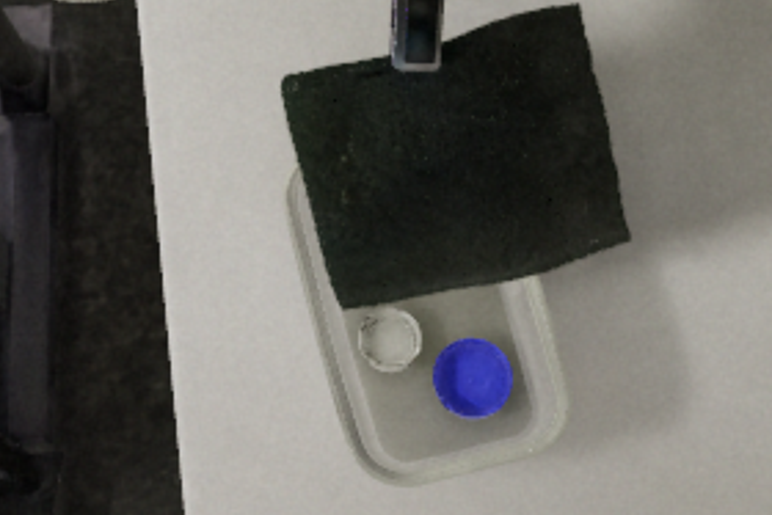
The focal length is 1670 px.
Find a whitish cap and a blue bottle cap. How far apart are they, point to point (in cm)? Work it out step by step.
Whitish cap: at (384, 342), depth: about 86.7 cm
Blue bottle cap: at (470, 373), depth: about 85.6 cm
Offset in the image plane: about 4.4 cm
Depth offset = 86.7 - 85.6 = 1.1 cm
Distance = sqrt(offset in the image plane^2 + depth offset^2) = sqrt(4.4^2 + 1.1^2) = 4.5 cm
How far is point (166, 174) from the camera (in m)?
0.918
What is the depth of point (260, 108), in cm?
92.5
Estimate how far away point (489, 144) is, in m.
0.786
